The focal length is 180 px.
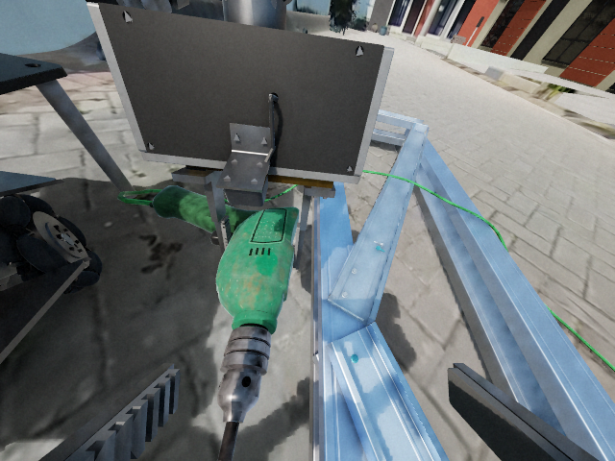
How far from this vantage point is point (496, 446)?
45 millimetres

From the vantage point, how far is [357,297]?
1.052 ft

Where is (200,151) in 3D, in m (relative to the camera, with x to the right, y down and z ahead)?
(-0.075, -0.056, 0.128)

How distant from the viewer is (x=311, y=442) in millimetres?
261

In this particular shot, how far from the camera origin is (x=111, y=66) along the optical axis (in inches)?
4.13

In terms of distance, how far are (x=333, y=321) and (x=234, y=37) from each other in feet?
1.067

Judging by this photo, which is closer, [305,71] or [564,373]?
[305,71]

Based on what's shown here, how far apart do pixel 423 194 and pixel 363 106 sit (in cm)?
72.7

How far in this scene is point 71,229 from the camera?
0.357 m

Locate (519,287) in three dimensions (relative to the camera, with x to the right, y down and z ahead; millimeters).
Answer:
(450, 122, 389)

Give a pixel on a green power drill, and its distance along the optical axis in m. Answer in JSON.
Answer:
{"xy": [258, 291], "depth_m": 0.143}

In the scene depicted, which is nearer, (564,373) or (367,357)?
(367,357)

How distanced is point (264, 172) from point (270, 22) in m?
0.079

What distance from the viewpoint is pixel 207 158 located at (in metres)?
0.131

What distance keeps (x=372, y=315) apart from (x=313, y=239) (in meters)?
0.248

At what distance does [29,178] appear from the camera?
1.071ft

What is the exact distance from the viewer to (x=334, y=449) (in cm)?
20.6

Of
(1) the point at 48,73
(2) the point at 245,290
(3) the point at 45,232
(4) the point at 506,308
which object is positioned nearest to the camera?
(2) the point at 245,290
